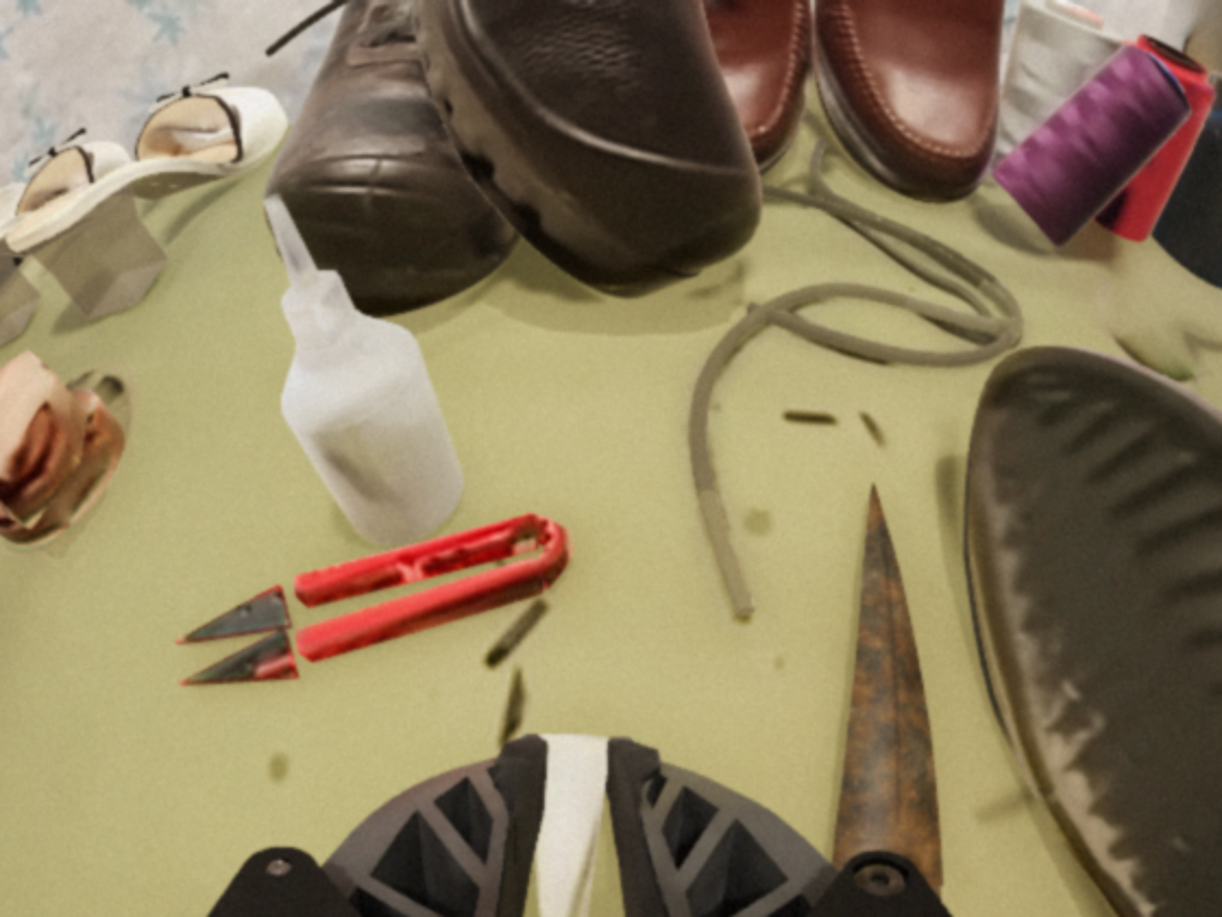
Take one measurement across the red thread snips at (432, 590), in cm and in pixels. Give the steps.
Physical size ≈ 2.2 cm
Edge pixels: (420, 542), (442, 625)
Apparent size = sqrt((442 - 420)^2 + (625 - 542)^2) = 86 px
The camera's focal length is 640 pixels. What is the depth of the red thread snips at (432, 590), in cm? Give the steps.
Distance = focal length * physical size / apparent size = 640 * 2.2 / 86 = 16.4 cm
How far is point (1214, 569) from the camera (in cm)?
7.2
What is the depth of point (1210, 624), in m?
0.073
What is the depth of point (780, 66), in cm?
22.1
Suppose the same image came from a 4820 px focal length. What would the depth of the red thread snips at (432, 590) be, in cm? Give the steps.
Distance = focal length * physical size / apparent size = 4820 * 2.2 / 86 = 123.3 cm
